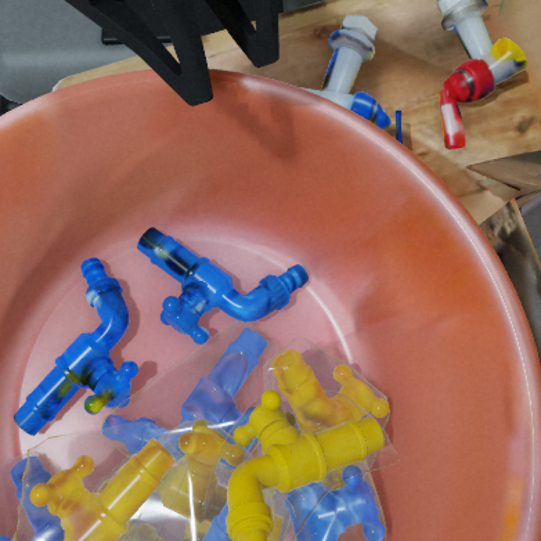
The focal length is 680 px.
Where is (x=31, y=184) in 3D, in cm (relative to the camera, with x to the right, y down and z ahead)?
(-14.6, -5.2, 40.1)

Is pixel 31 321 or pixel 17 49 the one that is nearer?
pixel 31 321

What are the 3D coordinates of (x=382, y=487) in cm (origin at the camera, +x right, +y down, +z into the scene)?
(6.6, 12.7, 42.9)

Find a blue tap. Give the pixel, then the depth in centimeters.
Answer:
(80, 365), 42.6 centimeters

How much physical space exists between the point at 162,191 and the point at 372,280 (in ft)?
0.485

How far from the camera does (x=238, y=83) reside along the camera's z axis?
0.381 meters

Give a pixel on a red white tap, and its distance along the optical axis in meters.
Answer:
(487,68), 0.479 meters

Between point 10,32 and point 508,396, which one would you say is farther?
point 10,32

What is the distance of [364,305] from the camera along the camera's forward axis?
0.447 meters

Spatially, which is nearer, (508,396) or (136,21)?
(136,21)

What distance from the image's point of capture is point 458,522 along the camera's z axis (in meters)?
0.373

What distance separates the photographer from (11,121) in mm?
370

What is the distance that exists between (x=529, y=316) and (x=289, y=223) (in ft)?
0.503

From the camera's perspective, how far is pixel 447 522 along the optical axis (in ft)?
1.243

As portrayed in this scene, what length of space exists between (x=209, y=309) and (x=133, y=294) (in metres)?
0.057

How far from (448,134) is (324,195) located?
0.441 feet

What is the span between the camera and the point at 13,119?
1.214 feet

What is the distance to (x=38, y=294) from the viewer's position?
1.479ft

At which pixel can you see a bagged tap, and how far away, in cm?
[310, 371], 40.0 cm

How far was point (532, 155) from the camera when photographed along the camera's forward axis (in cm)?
44.5
